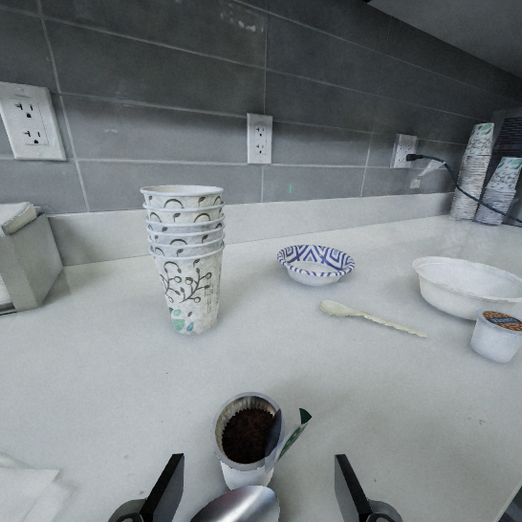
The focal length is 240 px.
how much do we shift the wrist sideways to center the fingers on the spoon at pixel (331, 309)
Give it in mm. Return JSON. Use signs: + is right. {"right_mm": 105}
Sideways distance, fingertips to the stacked cup at pixel (167, 197) in mm? Return JSON. Use signs: + is right. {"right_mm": -92}
What lateral offset separates the spot at (3, 246) from the gripper's fingertips in mm? Return JSON. Count right as positive. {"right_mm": -336}
